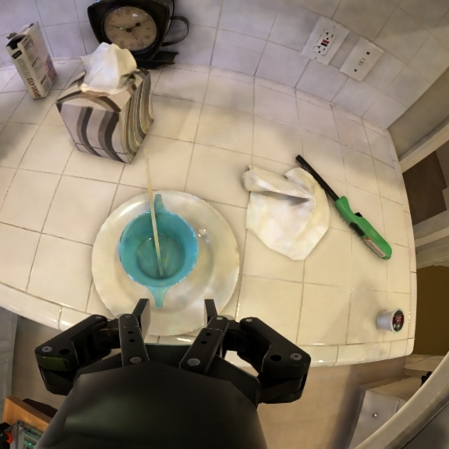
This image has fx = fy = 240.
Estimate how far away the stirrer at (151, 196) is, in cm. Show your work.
Real size ≈ 17.0 cm
Edge pixels: (145, 148), (161, 275)
Size in the image = √((161 − 145)² + (275 − 148)²) = 128 px
Distance = focal length × real size ÷ size in the image = 240 × 17.0 ÷ 128 = 31.9 cm
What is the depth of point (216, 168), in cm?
41.6
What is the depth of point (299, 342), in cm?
33.5
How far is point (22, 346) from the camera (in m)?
1.041
